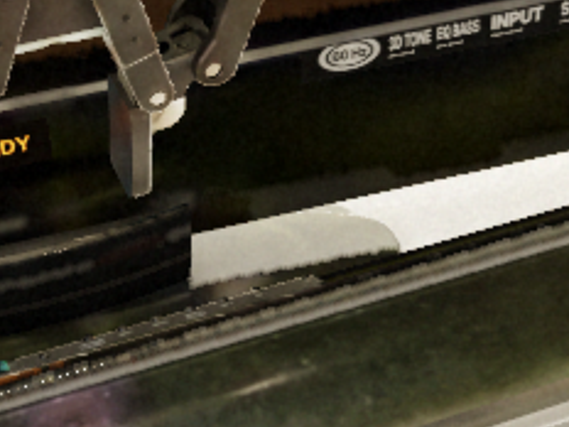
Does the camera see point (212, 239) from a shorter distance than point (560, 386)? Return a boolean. False
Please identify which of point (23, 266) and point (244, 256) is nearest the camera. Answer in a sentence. Comparing point (23, 266) with point (244, 256), the nearer to the camera is point (23, 266).
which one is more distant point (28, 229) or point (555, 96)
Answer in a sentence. Ranking point (28, 229) and point (555, 96) by depth, the farther comes out as point (555, 96).
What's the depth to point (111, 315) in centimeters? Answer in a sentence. In camera coordinates, point (111, 315) has a depth of 52.6 cm.
